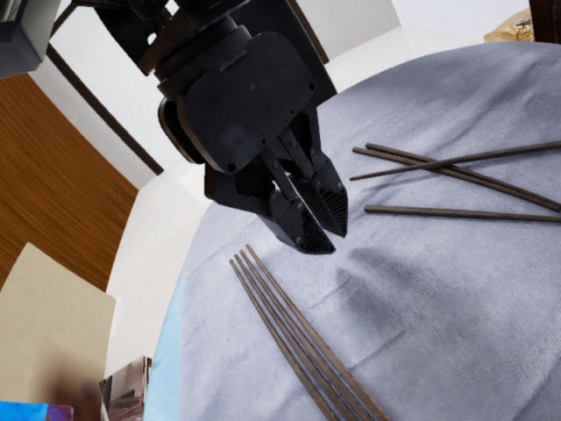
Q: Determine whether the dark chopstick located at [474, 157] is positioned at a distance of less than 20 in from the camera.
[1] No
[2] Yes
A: [2]
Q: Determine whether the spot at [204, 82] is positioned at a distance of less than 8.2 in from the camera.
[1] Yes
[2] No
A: [1]
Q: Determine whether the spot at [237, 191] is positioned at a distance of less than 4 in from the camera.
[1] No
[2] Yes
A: [1]
